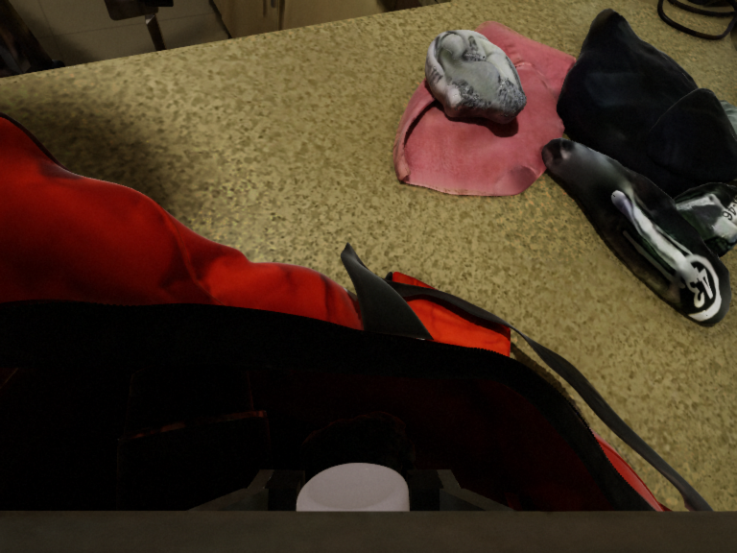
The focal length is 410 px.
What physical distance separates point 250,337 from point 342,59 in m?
0.370

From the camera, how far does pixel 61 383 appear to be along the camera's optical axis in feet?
0.807

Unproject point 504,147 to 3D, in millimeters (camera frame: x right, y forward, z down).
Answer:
(130, 393, -124)

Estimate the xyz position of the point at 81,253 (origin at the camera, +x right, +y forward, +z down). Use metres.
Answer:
(-0.085, 0.121, -0.007)

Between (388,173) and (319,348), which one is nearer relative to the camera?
(319,348)

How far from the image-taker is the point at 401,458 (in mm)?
226

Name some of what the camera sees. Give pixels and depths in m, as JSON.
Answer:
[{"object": "black cloth", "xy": [685, 137], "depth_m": 0.412}, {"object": "black sock", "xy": [669, 250], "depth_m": 0.380}]

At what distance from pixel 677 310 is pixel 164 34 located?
174.3cm

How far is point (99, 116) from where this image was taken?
12.83 inches

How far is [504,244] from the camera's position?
0.366m

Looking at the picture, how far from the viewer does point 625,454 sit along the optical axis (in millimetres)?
315

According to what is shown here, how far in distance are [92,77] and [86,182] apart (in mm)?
276

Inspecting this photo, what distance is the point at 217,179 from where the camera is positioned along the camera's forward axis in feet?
1.076

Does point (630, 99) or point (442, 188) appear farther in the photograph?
point (630, 99)

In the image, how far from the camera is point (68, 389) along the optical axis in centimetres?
24.5

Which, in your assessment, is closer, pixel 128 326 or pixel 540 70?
pixel 128 326

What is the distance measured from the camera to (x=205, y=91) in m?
0.358

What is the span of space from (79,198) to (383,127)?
30.2 cm
